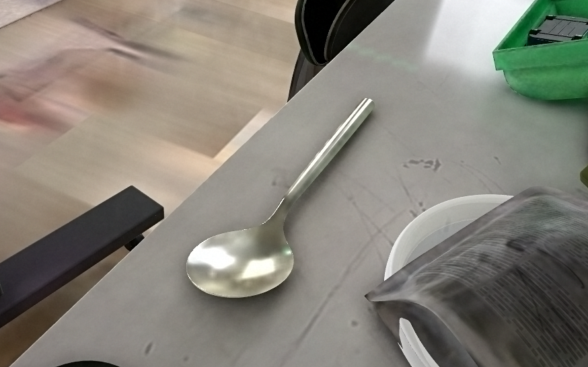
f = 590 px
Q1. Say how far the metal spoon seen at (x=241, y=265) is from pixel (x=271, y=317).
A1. around 2.4 cm

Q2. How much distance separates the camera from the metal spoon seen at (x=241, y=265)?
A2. around 22.6 cm

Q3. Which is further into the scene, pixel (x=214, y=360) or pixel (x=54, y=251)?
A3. pixel (x=54, y=251)

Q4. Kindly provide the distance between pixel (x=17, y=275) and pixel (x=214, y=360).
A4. around 73.3 cm

